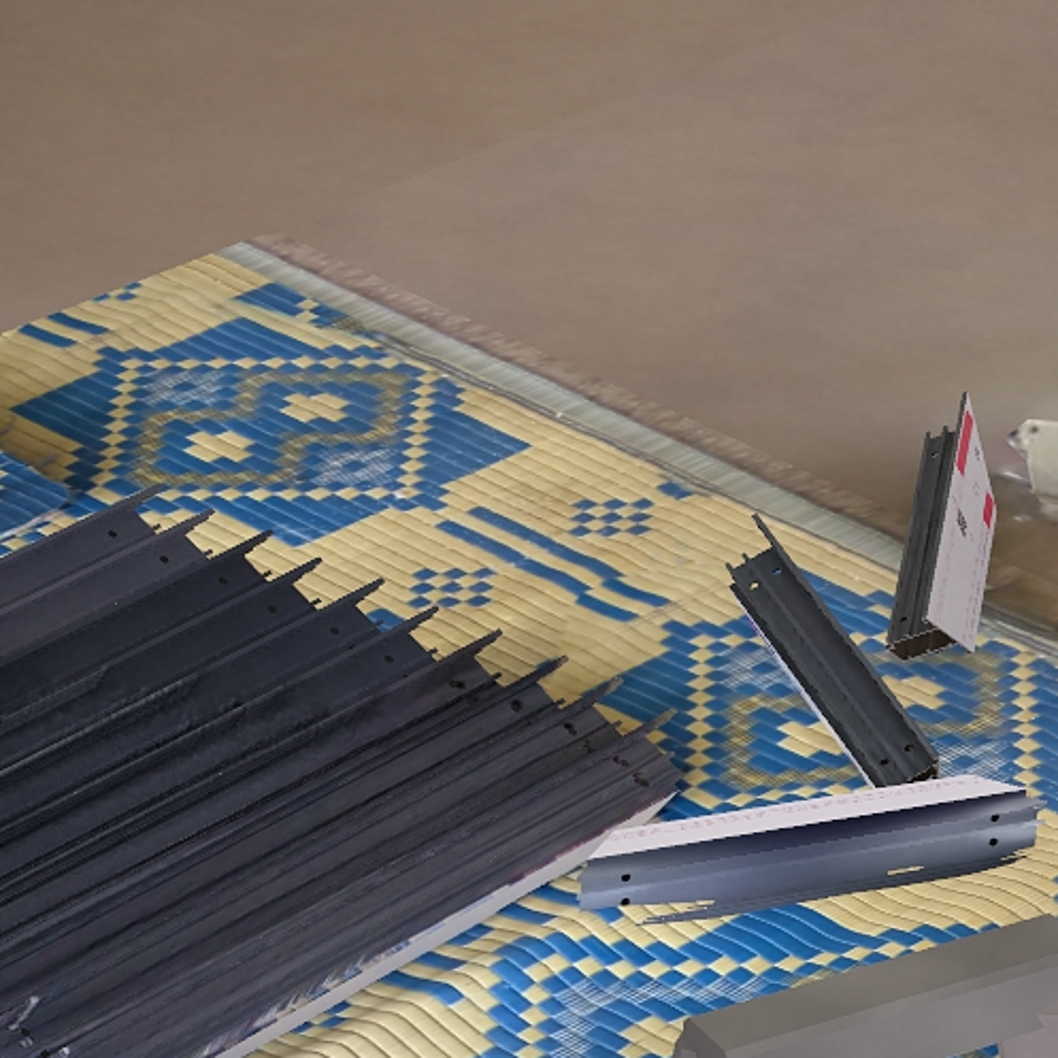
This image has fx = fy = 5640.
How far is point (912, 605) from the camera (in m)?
4.605
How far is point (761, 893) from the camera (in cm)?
428.7
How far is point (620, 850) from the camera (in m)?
4.236
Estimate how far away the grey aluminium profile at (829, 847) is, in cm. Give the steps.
Real span ~ 36.9 cm
Edge pixels: (581, 887), (1036, 815)
Apparent span = sqrt((1036 - 581)**2 + (887 - 815)**2) = 461 px
Distance = focal length * real span / apparent span = 5640 * 36.9 / 461 = 451.4 cm
